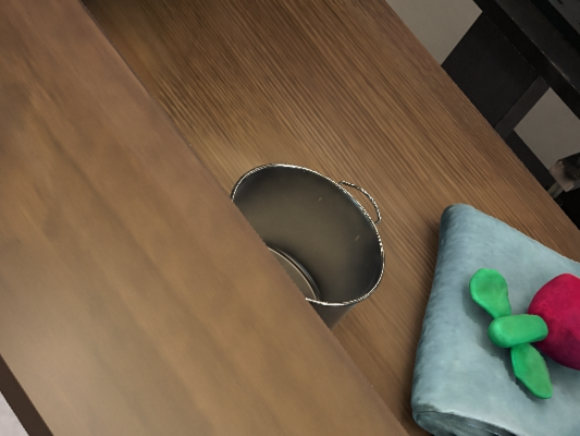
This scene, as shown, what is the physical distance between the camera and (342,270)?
729 mm

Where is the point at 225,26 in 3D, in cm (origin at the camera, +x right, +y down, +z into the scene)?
(-4.4, -13.2, 86.7)

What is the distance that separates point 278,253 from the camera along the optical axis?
754 mm

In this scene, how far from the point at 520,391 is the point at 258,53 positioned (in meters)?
0.30

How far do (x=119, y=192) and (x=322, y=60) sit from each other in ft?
1.25

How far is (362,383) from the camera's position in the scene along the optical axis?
1.770 feet

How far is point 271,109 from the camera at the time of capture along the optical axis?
835 mm

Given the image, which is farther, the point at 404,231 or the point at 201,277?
the point at 404,231

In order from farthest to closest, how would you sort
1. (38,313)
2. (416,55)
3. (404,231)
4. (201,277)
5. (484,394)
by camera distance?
(416,55), (404,231), (484,394), (201,277), (38,313)

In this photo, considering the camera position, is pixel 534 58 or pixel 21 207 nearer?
pixel 21 207

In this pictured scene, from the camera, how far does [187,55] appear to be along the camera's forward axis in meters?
0.83

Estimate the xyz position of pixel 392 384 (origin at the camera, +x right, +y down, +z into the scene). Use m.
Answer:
(0.060, 0.097, 0.734)

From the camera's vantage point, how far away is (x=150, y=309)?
0.51 meters

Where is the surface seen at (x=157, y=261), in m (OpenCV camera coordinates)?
(-0.056, 0.018, 0.529)

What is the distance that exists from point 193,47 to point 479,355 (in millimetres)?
280

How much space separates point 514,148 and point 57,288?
5.499 ft

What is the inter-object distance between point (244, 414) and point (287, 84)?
1.304 feet

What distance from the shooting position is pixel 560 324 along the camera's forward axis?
0.75 metres

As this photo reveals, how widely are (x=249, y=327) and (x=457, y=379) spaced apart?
0.757 ft

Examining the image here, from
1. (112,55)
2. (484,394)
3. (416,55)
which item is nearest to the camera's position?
(112,55)

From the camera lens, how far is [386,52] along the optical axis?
940mm

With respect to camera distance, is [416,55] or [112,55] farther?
[416,55]

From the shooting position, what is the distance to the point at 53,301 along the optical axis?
1.617ft
